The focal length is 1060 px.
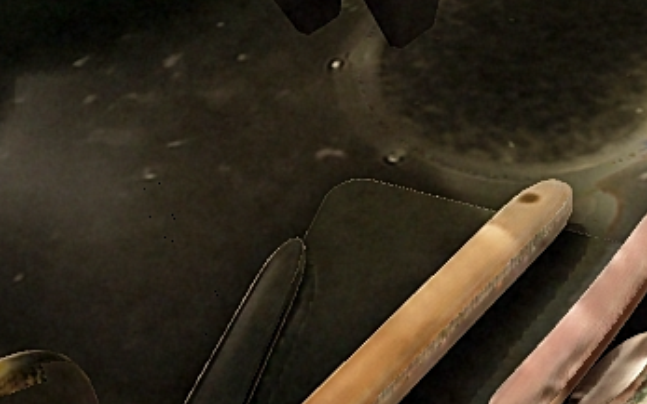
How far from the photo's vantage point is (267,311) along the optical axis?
1.069 ft

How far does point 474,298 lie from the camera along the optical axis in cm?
31.9

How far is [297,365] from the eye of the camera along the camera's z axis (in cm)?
32.2

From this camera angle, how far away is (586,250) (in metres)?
0.35

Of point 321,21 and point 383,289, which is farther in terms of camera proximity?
point 383,289

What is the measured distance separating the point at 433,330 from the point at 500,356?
2.5 cm

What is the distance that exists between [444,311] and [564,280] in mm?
47

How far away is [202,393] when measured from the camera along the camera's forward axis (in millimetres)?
307

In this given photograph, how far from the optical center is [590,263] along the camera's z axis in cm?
34.3

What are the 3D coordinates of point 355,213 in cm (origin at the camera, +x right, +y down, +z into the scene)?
(1.0, 0.4, 36.2)

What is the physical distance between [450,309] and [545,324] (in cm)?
3.3

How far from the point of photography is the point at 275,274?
1.101 feet

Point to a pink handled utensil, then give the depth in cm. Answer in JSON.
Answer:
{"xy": [564, 360], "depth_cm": 30.6}

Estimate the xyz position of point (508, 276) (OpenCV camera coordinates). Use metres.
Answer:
(0.055, 0.022, 0.328)

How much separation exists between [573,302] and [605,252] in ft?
0.08

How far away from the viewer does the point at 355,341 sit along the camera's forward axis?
32.7cm
